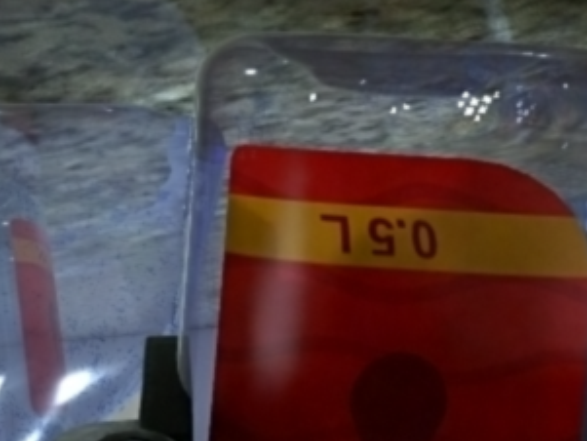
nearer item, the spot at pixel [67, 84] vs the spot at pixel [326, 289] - The spot at pixel [326, 289].
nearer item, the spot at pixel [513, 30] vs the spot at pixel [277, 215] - The spot at pixel [277, 215].
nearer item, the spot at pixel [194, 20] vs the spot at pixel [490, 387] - The spot at pixel [490, 387].
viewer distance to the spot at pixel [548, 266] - 13.1 cm.
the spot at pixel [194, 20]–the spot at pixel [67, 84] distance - 4.4 cm.
